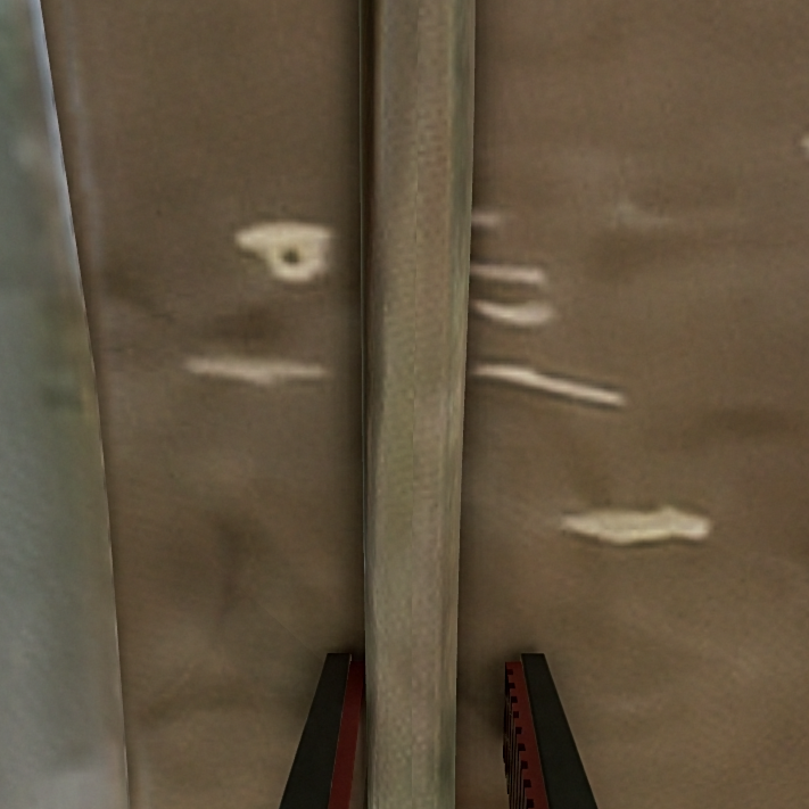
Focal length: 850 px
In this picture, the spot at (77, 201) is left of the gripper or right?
Left
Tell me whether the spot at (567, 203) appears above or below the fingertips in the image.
Above
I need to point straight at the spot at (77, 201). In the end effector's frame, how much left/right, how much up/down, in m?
Left: 0.062 m, up: 0.095 m
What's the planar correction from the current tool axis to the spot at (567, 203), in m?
Right: 0.023 m, up: 0.095 m
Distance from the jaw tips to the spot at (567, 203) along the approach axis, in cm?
1.3 cm
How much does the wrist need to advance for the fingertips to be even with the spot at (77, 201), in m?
0.011 m
